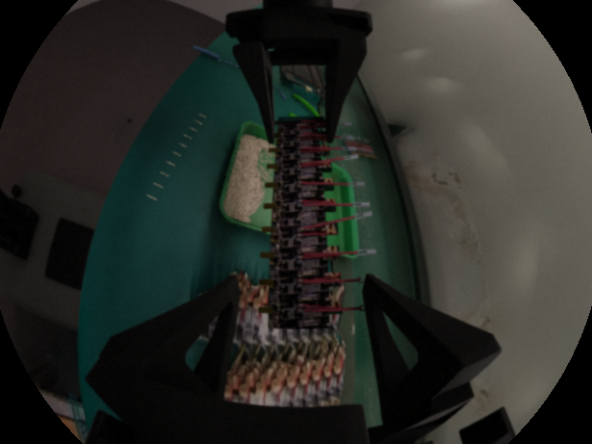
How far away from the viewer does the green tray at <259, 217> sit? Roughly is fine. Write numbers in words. twenty-six centimetres
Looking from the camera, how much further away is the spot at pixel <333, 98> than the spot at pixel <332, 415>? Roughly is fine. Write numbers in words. ten centimetres
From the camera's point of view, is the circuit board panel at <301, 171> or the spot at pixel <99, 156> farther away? the spot at pixel <99, 156>
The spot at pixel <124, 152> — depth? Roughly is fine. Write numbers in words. seventy-five centimetres
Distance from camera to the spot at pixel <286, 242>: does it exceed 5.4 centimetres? yes
